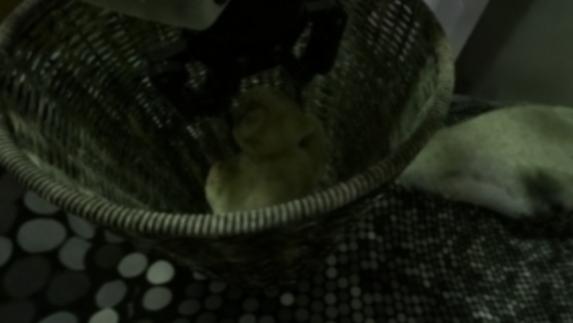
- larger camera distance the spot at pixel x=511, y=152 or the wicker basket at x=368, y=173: The spot at pixel x=511, y=152.
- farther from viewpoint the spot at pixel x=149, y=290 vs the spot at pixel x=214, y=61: The spot at pixel x=149, y=290.
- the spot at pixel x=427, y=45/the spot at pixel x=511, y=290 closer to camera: The spot at pixel x=427, y=45.
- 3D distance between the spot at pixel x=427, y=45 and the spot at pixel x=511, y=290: 0.375 m.
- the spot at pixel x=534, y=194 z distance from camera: 0.401 m.
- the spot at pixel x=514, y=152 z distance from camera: 0.422 m.
